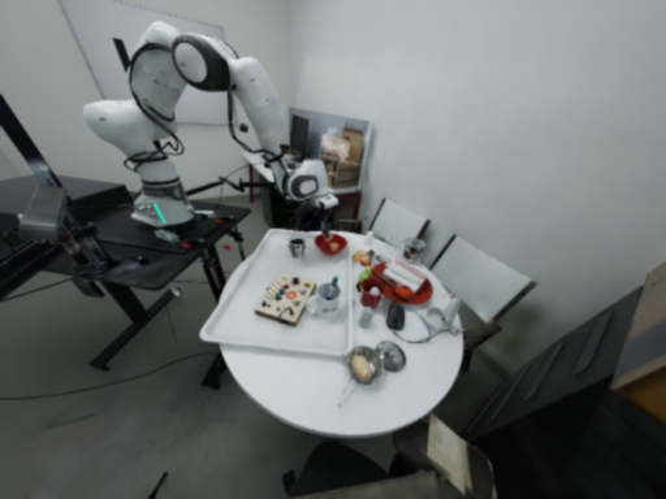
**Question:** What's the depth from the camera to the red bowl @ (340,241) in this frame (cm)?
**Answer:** Depth: 102.7 cm.

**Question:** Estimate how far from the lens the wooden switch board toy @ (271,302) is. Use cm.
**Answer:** I'd estimate 67.6 cm.

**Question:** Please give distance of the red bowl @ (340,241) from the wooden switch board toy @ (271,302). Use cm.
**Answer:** Roughly 48.5 cm in a straight line.

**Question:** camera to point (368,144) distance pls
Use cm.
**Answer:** The camera is 168.0 cm from point (368,144).

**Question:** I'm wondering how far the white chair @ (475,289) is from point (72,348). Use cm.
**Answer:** approx 240.4 cm

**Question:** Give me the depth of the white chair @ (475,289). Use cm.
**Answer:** Close to 110.4 cm.

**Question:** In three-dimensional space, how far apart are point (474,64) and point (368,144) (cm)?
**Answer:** About 78.4 cm apart.

